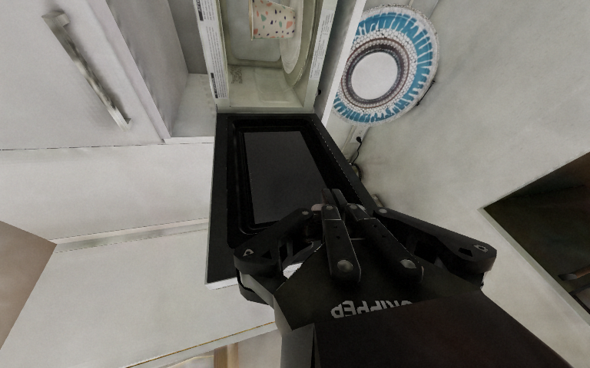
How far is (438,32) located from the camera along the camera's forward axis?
652mm

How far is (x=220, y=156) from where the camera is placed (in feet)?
1.080

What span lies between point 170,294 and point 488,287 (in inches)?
41.75

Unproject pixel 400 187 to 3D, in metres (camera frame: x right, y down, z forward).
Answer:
(0.525, 0.017, 0.880)

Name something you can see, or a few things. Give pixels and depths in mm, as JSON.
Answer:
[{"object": "speckled paper cup", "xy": [266, 11], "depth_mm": 423}]

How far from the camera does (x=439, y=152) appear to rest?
0.691 m

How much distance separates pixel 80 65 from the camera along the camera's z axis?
0.269 m

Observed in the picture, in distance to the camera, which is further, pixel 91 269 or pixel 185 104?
pixel 91 269

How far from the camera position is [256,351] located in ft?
2.536

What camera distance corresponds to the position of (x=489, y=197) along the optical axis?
1.836ft

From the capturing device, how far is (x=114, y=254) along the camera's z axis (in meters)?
0.640

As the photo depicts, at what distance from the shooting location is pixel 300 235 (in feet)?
0.403

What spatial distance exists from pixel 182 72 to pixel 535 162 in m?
1.047

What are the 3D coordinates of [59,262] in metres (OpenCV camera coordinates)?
(-0.802, 0.268, 0.602)

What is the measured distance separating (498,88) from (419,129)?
0.252m

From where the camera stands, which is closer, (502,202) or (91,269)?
(91,269)

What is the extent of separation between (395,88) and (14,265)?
1670 millimetres

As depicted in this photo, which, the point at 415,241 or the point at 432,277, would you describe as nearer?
the point at 432,277
